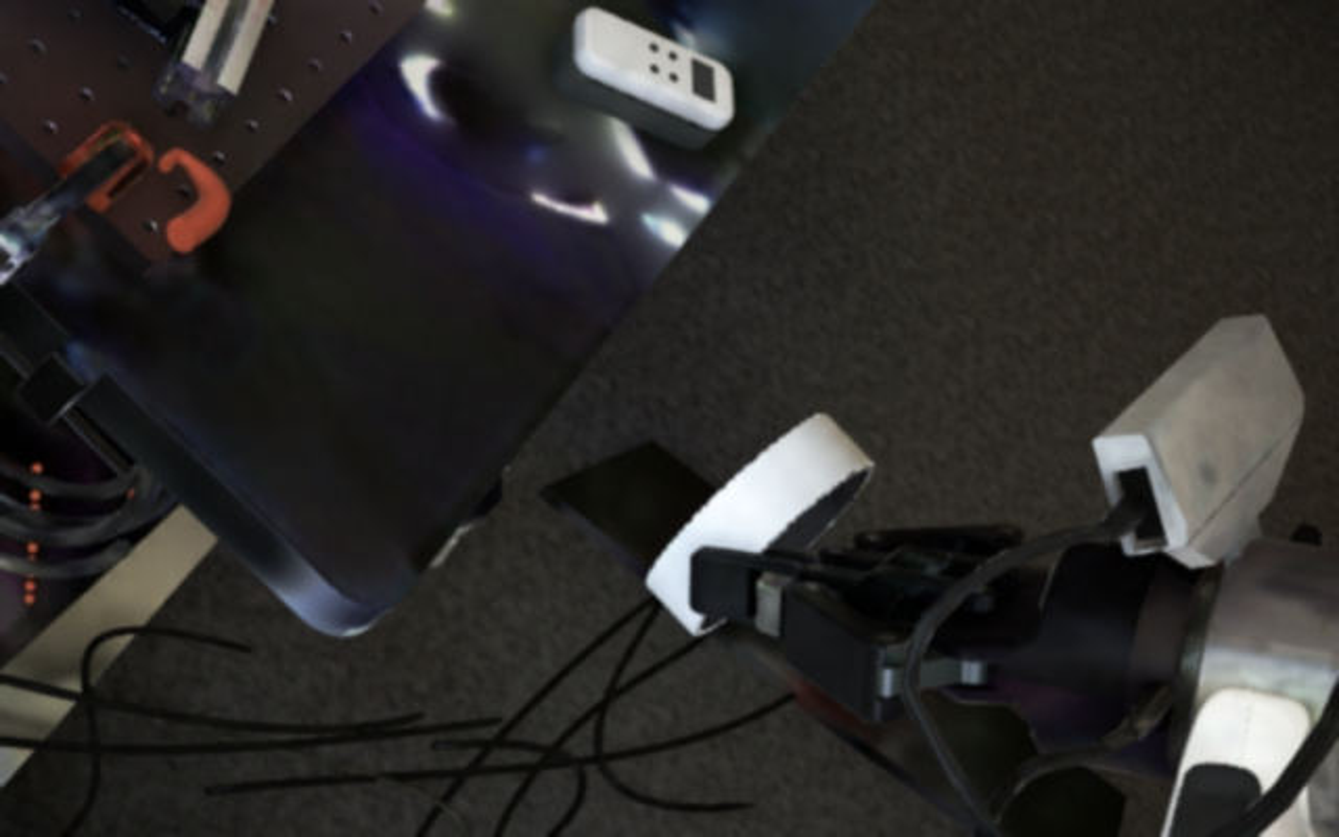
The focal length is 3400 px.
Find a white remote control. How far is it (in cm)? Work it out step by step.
Pixel: (643, 72)
Edges: (553, 39), (731, 119)
Apparent span = sqrt((731 - 553)^2 + (119 - 39)^2) = 195 px
True span: about 8.4 cm
Depth = focal length * true span / apparent span = 3400 * 8.4 / 195 = 146.5 cm
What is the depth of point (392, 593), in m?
1.251
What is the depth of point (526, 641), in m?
2.317
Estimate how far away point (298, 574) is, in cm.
123.9
